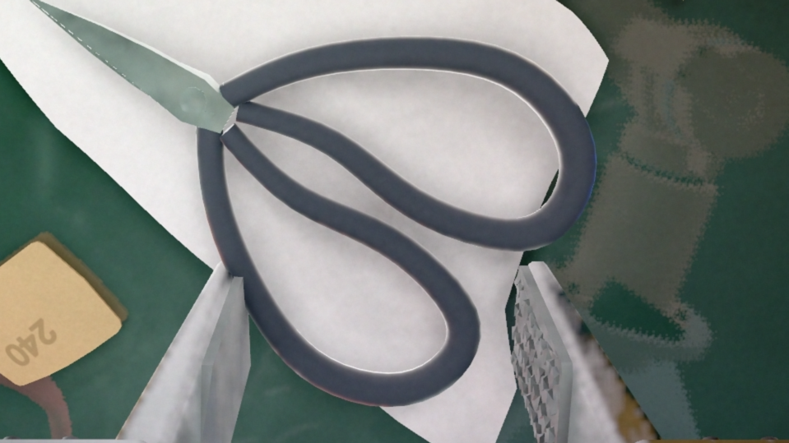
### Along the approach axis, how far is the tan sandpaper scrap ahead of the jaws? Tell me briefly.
I'd say 1.4 centimetres.

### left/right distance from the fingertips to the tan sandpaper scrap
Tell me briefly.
About 8.2 centimetres to the left, I think.

